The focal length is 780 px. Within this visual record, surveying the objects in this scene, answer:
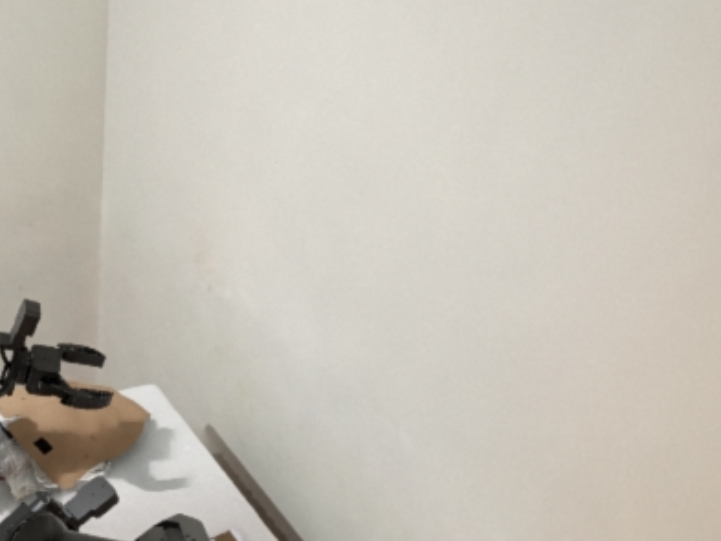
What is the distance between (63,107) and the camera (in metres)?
2.213

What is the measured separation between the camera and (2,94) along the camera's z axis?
82.25 inches

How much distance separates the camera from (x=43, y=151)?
7.331 ft

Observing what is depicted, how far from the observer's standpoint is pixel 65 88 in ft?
7.193

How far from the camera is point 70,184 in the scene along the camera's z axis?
2337mm

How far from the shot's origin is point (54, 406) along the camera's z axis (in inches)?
58.76

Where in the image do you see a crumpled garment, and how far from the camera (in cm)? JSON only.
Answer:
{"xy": [11, 463], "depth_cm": 139.9}

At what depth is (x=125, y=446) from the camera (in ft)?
5.060
